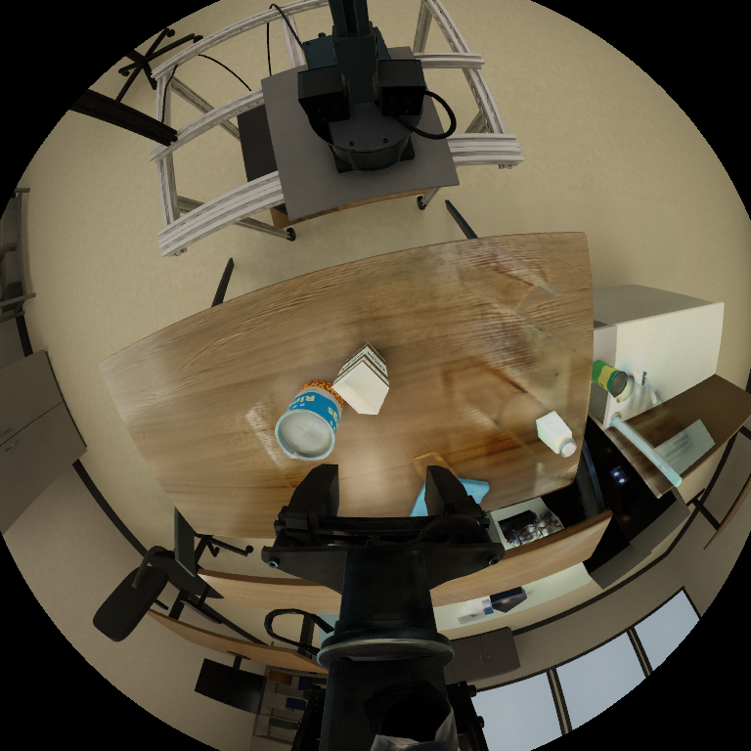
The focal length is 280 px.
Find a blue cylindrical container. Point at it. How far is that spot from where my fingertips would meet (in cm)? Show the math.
Where the fingertips would meet: pixel (382, 482), depth ≈ 15.7 cm
Blue cylindrical container: pixel (307, 425), depth ≈ 29.0 cm
Forward = object depth - fingertip depth = 29.0 - 15.7 = 13.3 cm
Right of the fingertips ≈ -7.7 cm
Down from the fingertips ≈ -0.9 cm
Total distance = sqrt(forward^2 + right^2 + down^2) = sqrt(13.3^2 + (-7.7)^2 + (-0.9)^2) = 15.4 cm
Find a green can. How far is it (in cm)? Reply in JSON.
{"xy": [614, 386], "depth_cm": 44.6}
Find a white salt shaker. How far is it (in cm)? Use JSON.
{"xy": [552, 434], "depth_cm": 32.8}
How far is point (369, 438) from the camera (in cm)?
38.1
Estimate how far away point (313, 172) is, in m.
0.254
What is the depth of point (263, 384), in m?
0.354
